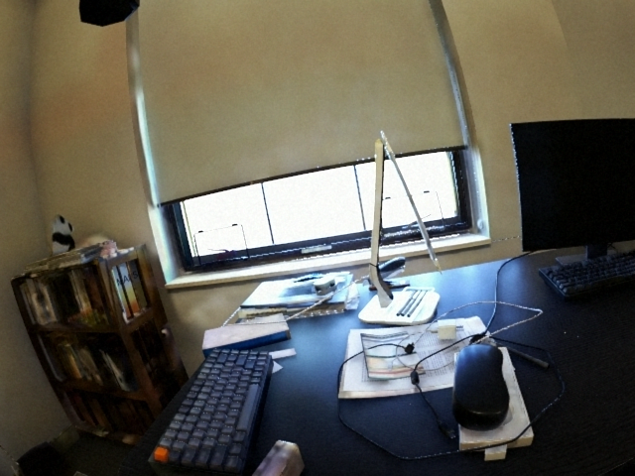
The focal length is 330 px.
1. What's the range from the camera to the blue grey keyboard seen at column 225, row 418?
[A] 0.408m
[B] 0.197m
[A] 0.408m
2. How long would a straight line from the black keyboard seen at column 580, row 274 to the dark pen like stick seen at column 540, row 363 be?
[A] 0.167m
[B] 0.352m
[B] 0.352m
3. depth from camera for pixel column 216, row 85
[A] 3.715m
[B] 6.745m
[C] 2.046m
[D] 1.127m
[D] 1.127m
4. Based on this photo, what's the distance between the blue grey keyboard seen at column 225, row 418 and the desk lamp seen at column 386, row 295?
[A] 0.472m
[B] 0.286m
[A] 0.472m
5. Given 0.4m, is the desk lamp seen at column 386, row 295 nearer the camera than that?
[A] No
[B] Yes
[A] No
